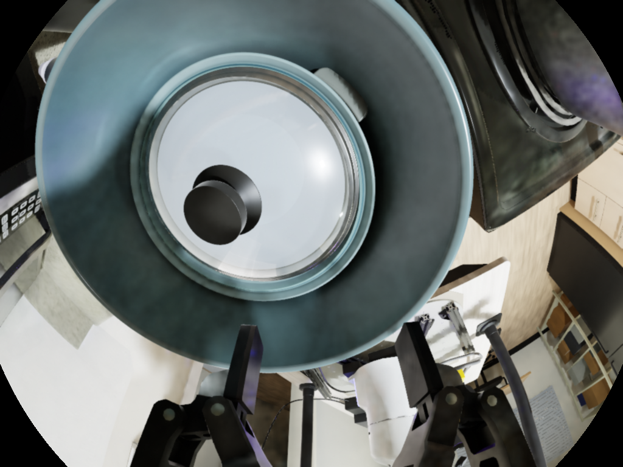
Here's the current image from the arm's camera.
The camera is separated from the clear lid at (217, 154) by 14.2cm.
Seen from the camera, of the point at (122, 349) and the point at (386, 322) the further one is the point at (122, 349).
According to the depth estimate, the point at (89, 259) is 14.2cm from the camera.
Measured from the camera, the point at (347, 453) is 116.3cm away.
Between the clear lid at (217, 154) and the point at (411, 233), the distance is 14.2cm.
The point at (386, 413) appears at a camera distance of 34.8cm.
